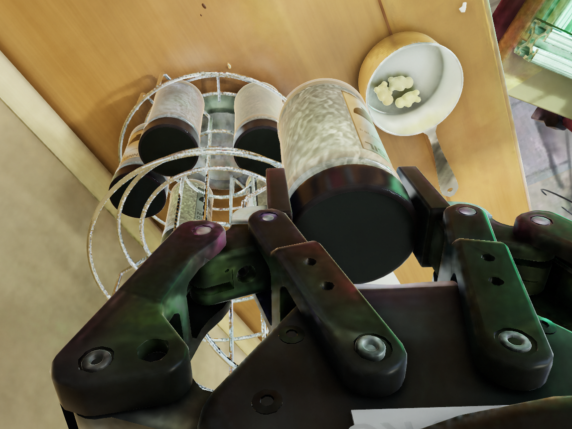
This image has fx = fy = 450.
Input: Give me the range from the camera to the spot at column 379, row 321.
Options: 3.8 centimetres | 8.3 centimetres
Output: 8.3 centimetres
Input: Looking at this photo, what's the depth of the spot at column 421, row 209?
Options: 14.6 centimetres | 10.0 centimetres
Output: 14.6 centimetres
Input: Estimate the camera's range to the spot at column 324, row 380.
Options: 7.9 centimetres | 12.6 centimetres
Output: 7.9 centimetres
